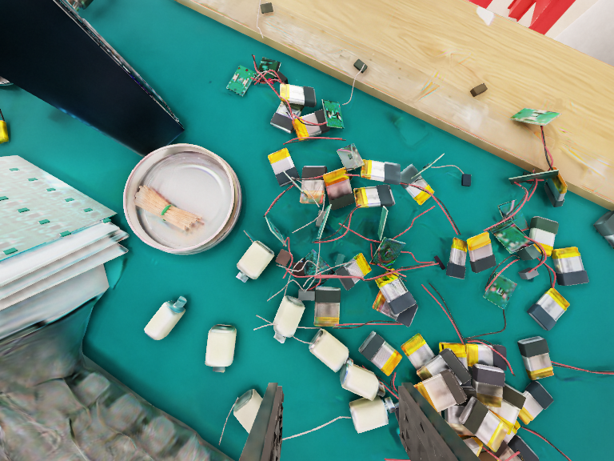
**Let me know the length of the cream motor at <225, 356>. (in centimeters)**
3.5cm

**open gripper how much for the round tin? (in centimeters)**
9.3cm

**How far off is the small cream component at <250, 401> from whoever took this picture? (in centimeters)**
15.8cm

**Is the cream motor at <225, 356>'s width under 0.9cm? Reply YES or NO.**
NO

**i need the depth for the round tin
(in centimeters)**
18.6cm

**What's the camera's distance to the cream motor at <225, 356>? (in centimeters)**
16.4cm

